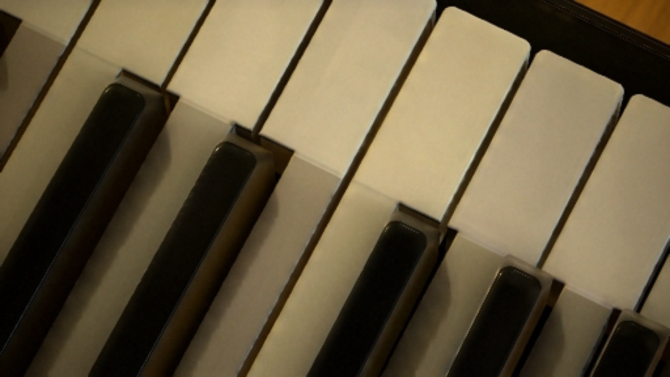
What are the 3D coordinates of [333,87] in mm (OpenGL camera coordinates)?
(0, 23, -593)

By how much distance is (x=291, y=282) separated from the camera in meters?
0.586

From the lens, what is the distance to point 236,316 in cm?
57.7

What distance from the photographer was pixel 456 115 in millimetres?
590

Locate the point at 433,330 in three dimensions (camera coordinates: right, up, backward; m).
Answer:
(0.022, -0.031, -0.576)

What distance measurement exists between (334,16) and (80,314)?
3.55 inches

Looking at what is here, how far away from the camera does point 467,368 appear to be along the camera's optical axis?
562 millimetres

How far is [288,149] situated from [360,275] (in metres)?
0.038

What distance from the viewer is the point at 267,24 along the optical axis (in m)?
0.598

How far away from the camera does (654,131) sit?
58.9cm

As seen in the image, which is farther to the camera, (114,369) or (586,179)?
(586,179)

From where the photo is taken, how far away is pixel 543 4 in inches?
24.42

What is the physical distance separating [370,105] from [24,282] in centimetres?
8.8

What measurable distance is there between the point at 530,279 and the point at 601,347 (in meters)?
0.051

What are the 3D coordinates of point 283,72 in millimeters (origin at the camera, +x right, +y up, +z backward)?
(-12, 26, -594)

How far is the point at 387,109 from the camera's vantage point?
60.3cm

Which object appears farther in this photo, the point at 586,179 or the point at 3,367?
the point at 586,179

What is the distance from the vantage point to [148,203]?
585 millimetres
